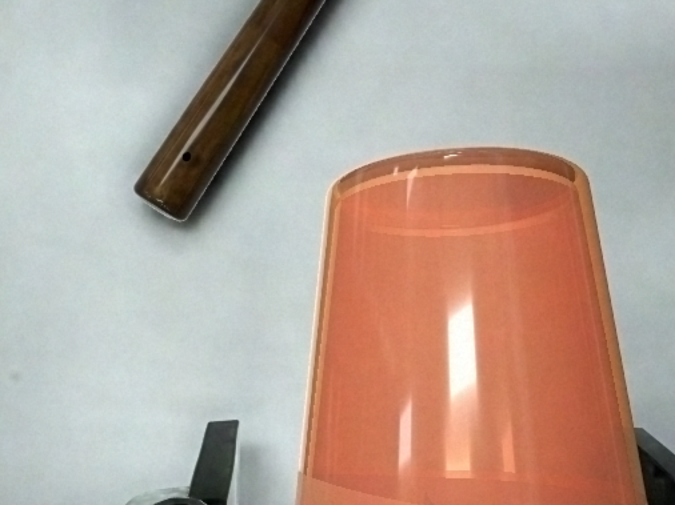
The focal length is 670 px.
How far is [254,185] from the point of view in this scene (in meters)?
0.185

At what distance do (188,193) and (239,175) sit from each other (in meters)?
0.018

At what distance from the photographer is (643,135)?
195 mm

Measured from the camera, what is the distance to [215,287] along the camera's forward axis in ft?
0.594

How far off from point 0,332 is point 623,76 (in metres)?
0.188

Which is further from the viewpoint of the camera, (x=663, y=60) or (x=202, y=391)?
(x=663, y=60)

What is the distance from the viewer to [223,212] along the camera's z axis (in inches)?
7.23

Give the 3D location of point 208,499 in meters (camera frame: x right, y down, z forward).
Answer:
(-0.023, 0.044, 0.117)

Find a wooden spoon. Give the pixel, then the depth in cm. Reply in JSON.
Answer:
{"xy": [272, 33], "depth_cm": 17.8}

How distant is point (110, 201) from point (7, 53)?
0.051 meters

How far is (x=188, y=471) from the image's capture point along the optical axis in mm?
175

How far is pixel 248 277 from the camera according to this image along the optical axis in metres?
0.182

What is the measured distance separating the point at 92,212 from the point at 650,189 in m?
0.156

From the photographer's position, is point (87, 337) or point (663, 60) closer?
point (87, 337)

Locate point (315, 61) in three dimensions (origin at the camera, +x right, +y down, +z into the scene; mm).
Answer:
(-6, -54, 191)

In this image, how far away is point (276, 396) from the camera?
17.9 centimetres

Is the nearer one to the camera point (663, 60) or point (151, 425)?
point (151, 425)

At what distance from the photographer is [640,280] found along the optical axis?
19.0cm
